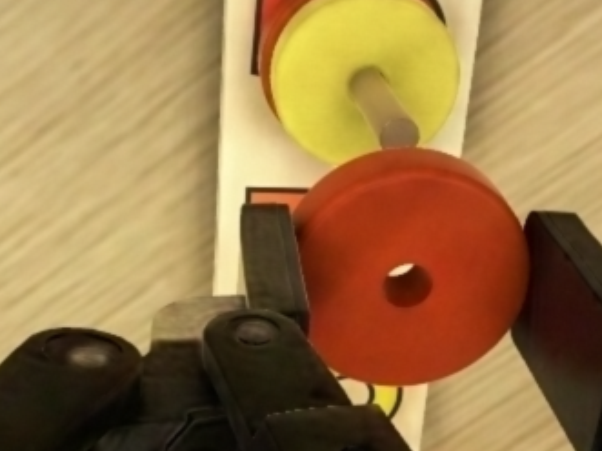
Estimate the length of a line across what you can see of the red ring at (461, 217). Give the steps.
True span ~ 3.7 cm
Edges: (397, 147), (432, 381)
Apparent span = sqrt((432 - 397)**2 + (381 - 147)**2) = 237 px
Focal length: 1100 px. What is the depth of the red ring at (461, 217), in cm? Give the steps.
Depth = focal length * true span / apparent span = 1100 * 3.7 / 237 = 17.2 cm
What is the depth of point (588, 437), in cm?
14.1
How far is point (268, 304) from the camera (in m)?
0.134
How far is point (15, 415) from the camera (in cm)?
10.5
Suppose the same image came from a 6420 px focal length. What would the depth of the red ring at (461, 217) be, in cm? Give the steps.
Depth = focal length * true span / apparent span = 6420 * 3.7 / 237 = 100.2 cm
